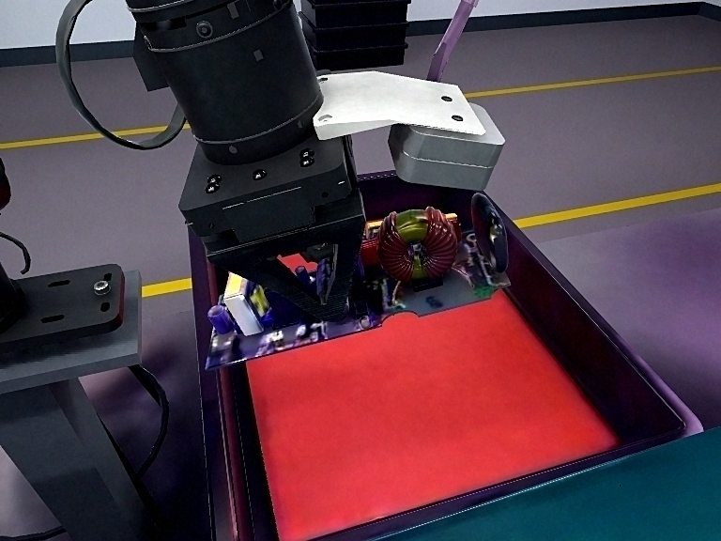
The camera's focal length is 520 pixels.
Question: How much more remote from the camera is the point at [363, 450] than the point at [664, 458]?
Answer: roughly 0.252 m

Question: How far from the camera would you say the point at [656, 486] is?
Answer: roughly 0.328 m

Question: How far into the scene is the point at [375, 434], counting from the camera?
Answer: roughly 0.612 m

